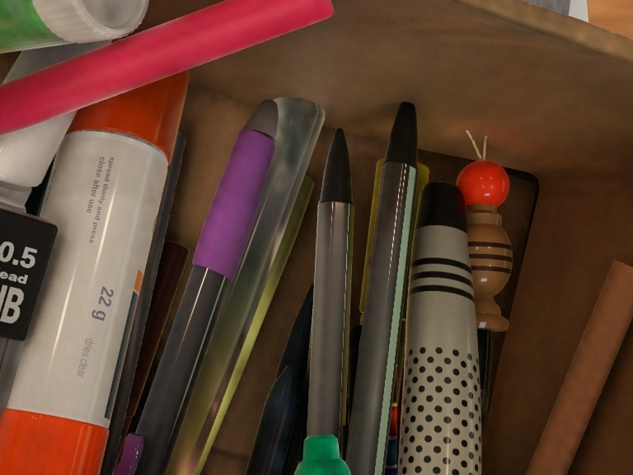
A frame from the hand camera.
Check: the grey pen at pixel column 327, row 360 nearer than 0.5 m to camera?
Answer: yes
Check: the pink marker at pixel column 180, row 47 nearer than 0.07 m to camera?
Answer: no
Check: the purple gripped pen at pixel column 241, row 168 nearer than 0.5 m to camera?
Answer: yes
